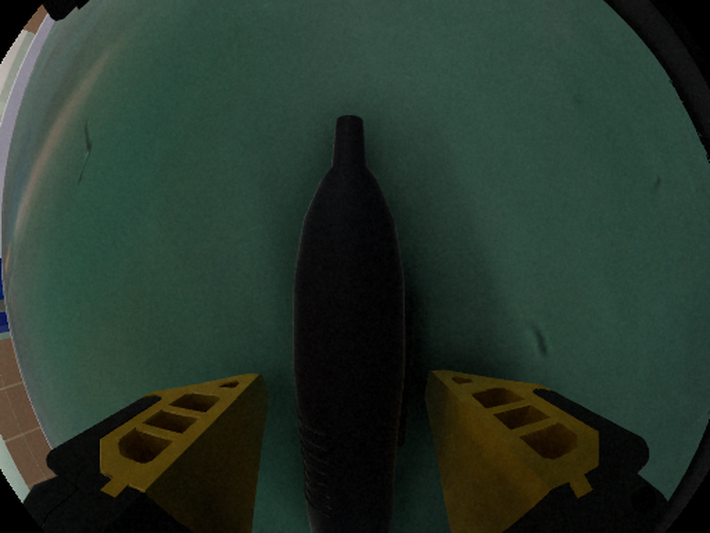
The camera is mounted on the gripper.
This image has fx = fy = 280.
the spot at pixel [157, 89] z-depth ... 11.6 cm
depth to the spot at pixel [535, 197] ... 7.7 cm
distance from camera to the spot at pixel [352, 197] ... 6.6 cm
